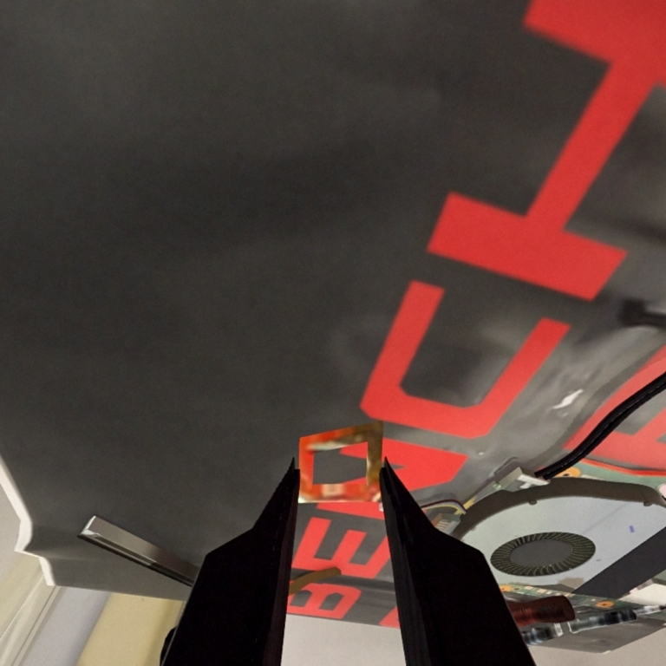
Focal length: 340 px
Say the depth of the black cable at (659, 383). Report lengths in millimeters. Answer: Maybe 97 millimeters.
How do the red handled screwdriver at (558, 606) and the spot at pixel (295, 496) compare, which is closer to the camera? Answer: Closer: the spot at pixel (295, 496)
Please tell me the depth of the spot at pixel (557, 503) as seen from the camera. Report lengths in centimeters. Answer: The camera is 13.0 centimeters from the spot at pixel (557, 503).
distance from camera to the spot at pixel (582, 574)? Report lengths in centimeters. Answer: Around 16.2 centimeters.
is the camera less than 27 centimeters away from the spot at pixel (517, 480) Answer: yes
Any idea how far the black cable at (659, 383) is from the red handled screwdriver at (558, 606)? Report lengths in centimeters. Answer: approx 17.1 centimeters
